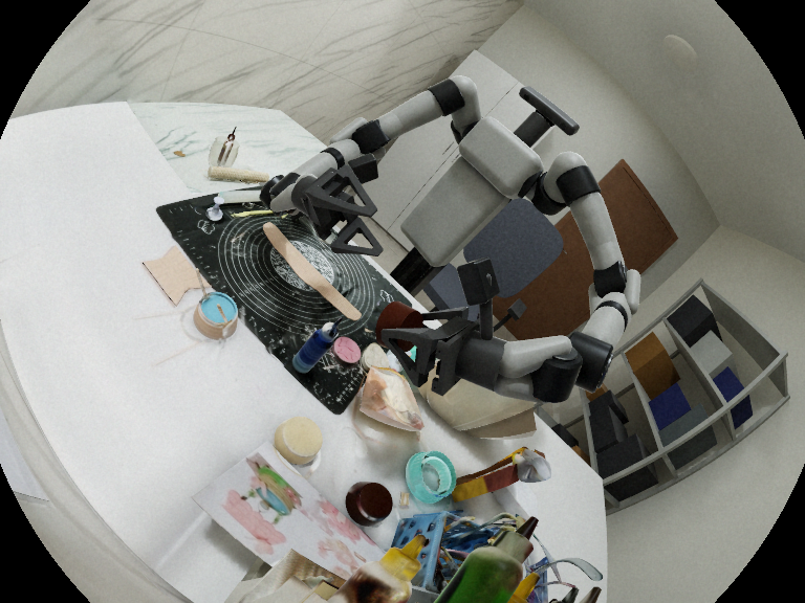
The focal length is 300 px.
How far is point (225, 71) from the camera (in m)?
0.74
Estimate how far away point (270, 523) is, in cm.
20.6
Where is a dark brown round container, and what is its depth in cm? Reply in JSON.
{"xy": [401, 314], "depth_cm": 36.1}
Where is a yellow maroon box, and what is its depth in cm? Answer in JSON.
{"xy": [529, 470], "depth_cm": 36.0}
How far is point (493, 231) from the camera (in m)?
1.73
